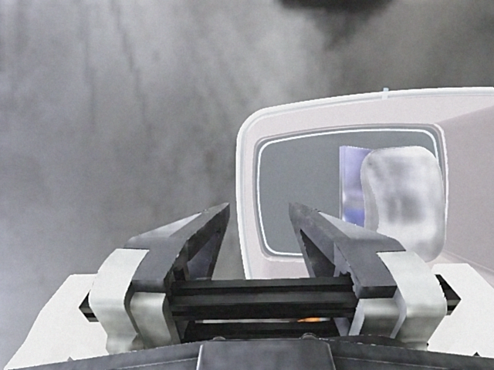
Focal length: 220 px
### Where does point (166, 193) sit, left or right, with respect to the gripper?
Left.

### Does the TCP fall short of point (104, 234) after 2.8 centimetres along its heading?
Yes.

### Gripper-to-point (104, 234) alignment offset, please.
Left by 16.3 centimetres and down by 7.5 centimetres.

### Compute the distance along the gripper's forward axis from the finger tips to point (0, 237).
~4.9 centimetres.

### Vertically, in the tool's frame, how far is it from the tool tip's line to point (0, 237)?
Down by 8.1 centimetres.

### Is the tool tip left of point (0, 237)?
No.

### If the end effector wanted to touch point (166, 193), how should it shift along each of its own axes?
Left by 9.4 centimetres, down by 3.3 centimetres and forward by 6.6 centimetres.

